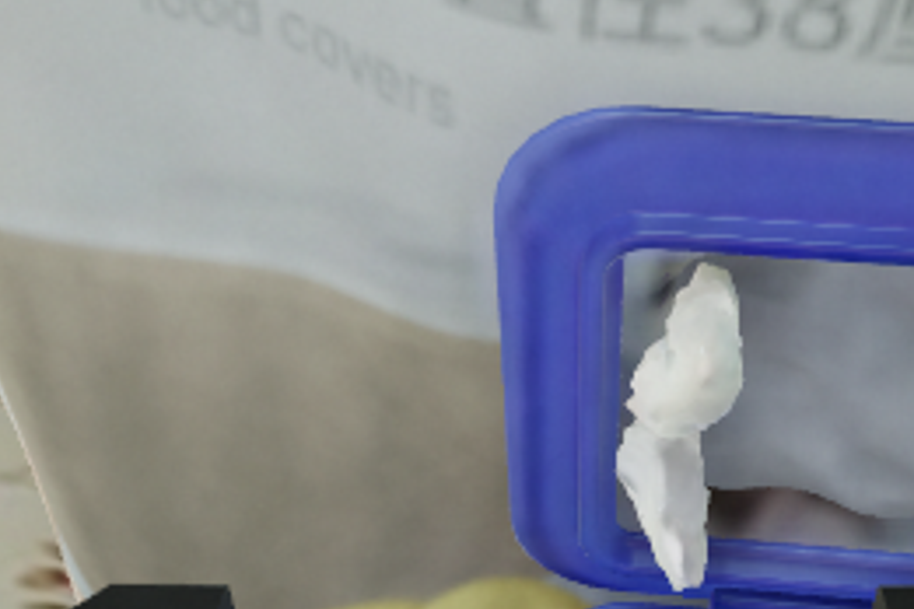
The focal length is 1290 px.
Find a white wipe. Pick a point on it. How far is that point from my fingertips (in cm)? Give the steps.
Where the fingertips would meet: pixel (554, 567), depth ≈ 10.4 cm
White wipe: pixel (670, 432), depth ≈ 10.7 cm
Forward = object depth - fingertip depth = 10.7 - 10.4 = 0.3 cm
Right of the fingertips ≈ 1.0 cm
Down from the fingertips ≈ -1.0 cm
Straight-line distance = √(forward² + right² + down²) = √(0.3² + 1.0² + (-1.0)²) = 1.4 cm
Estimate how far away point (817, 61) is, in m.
0.09
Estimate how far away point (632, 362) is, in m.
0.12
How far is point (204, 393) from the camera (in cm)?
12.6
